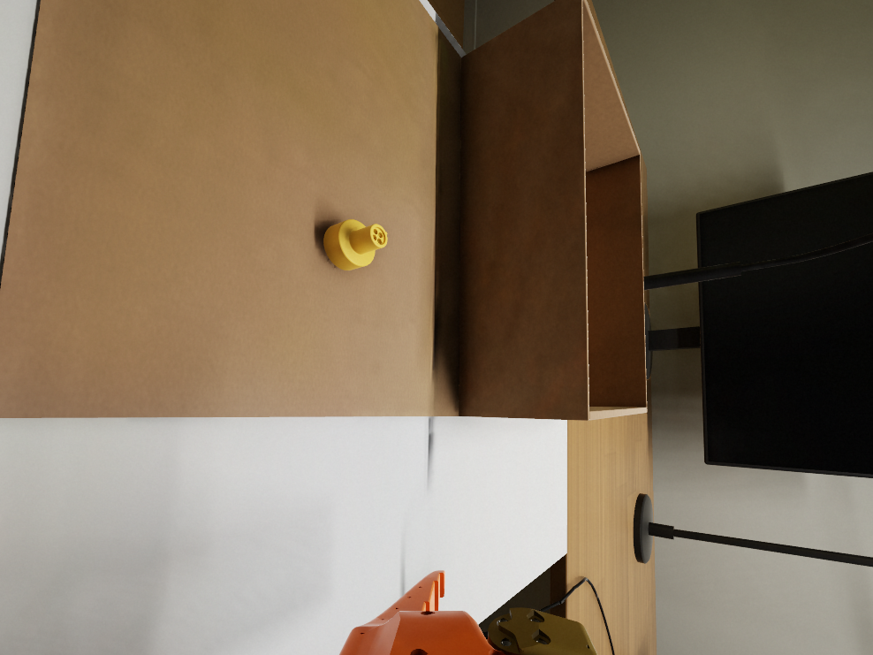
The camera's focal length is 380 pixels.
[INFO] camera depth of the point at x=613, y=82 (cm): 34.2
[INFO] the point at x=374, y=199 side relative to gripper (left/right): left
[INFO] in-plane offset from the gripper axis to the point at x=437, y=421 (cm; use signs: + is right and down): (-2.6, -7.0)
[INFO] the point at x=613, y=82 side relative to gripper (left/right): right
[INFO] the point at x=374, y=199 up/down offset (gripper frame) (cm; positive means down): -21.2
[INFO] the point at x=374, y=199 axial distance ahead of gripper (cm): 3.6
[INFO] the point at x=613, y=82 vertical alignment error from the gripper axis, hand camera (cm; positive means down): -36.9
